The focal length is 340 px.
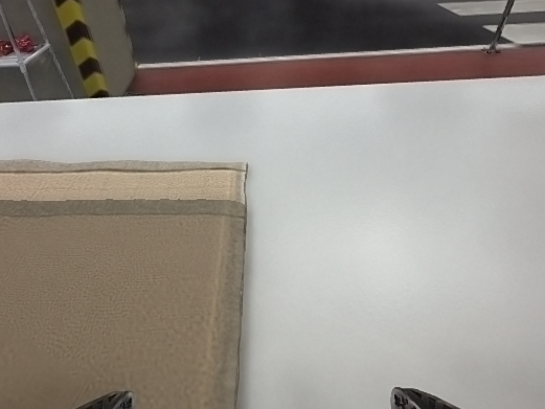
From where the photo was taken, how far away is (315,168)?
11.97 inches

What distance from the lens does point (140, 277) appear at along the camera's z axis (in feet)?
0.69

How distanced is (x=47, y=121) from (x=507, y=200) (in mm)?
452

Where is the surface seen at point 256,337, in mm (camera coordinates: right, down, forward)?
(-9, 72, 192)

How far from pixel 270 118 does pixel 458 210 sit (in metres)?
0.20

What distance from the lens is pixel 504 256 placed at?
0.771 ft

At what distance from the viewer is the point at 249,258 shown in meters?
0.23

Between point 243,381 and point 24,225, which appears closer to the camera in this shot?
point 243,381

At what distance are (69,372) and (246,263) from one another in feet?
0.37

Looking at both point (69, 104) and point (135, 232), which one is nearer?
point (135, 232)

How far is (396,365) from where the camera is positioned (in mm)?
183

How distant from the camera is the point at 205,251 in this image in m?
0.22

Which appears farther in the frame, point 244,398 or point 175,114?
point 175,114

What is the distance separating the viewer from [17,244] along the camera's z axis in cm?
22.8

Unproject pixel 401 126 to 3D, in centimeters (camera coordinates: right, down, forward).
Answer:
(13.1, -8.1, 35.7)

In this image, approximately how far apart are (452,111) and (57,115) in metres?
0.44

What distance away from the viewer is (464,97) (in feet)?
1.32

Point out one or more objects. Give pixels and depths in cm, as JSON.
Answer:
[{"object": "rack", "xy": [9, 59], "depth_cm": 148.7}]
